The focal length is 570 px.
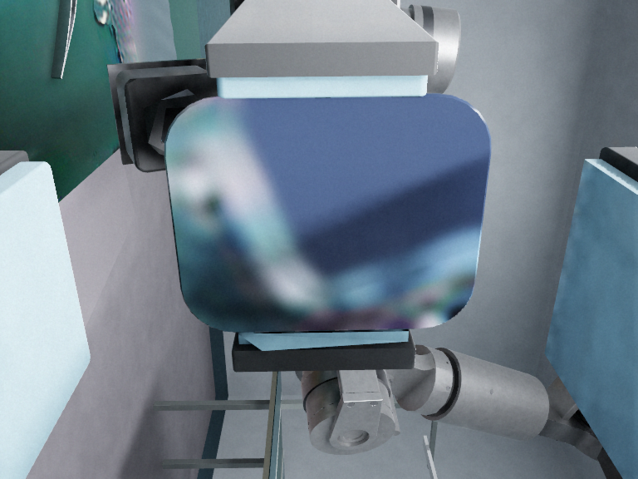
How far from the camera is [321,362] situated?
9.4 centimetres

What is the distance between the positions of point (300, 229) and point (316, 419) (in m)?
0.355

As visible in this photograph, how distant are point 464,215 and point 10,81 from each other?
358mm

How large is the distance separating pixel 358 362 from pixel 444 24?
0.939ft

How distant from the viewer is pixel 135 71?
147mm

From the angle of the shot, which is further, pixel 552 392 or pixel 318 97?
pixel 552 392

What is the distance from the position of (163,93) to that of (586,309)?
11.2 centimetres

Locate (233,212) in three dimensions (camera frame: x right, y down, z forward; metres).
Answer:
(-0.013, -0.004, 0.084)

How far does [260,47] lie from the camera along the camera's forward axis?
2.88 inches

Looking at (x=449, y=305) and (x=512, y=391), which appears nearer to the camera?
(x=449, y=305)

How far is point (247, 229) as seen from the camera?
8.5cm

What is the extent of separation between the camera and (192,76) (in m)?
0.143

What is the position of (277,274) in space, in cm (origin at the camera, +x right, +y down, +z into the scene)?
(-0.6, 0.5, 8.8)

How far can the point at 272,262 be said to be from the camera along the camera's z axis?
8.7 cm

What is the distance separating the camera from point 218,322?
9.2cm

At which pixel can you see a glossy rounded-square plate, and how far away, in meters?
(241,185), 0.082 meters

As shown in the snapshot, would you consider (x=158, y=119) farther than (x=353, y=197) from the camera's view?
Yes

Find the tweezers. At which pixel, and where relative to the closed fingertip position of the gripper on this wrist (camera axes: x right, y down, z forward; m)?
[63,25], offset (-0.189, -0.162, 0.348)

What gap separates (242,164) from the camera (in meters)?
0.081
